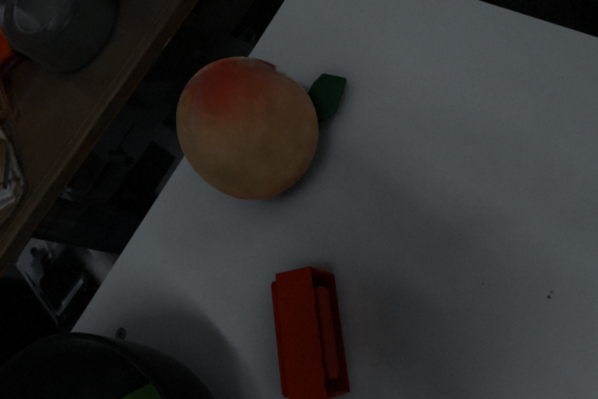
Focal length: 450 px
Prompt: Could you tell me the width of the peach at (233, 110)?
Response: approximately 7.0 cm

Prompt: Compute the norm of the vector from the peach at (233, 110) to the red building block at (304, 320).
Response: approximately 10.3 cm

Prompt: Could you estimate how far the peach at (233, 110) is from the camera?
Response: approximately 20.5 cm

